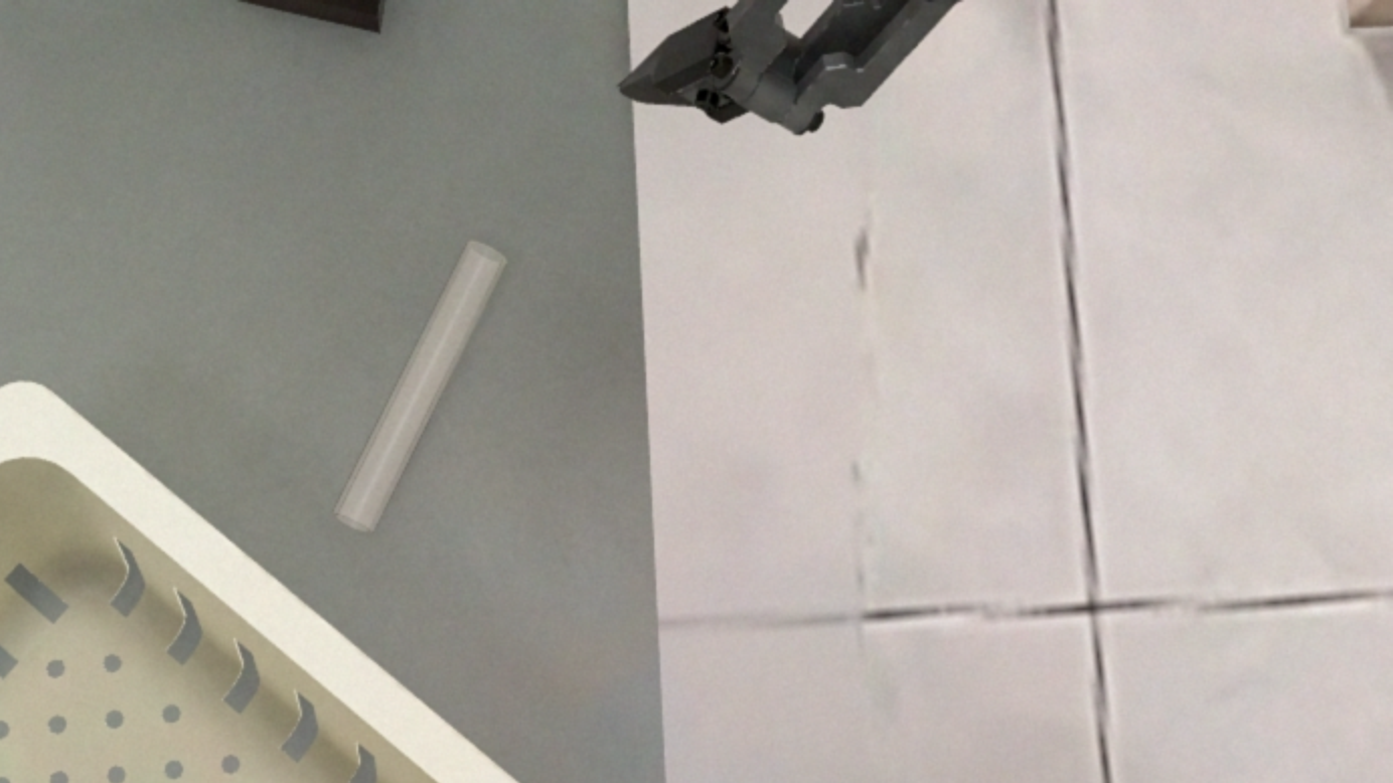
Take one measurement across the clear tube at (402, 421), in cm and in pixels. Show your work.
Real span ≈ 9.0 cm
Edges: (350, 526), (490, 247)
Span in pixels = sqrt((490 - 350)^2 + (526 - 247)^2) = 312 px
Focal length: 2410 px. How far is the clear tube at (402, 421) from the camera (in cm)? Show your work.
Depth = focal length * real span / span in pixels = 2410 * 9.0 / 312 = 69.5 cm
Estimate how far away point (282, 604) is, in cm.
59.3
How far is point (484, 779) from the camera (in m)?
0.585
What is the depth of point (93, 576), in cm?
67.2
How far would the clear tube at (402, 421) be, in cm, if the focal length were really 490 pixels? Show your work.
Depth = focal length * real span / span in pixels = 490 * 9.0 / 312 = 14.1 cm
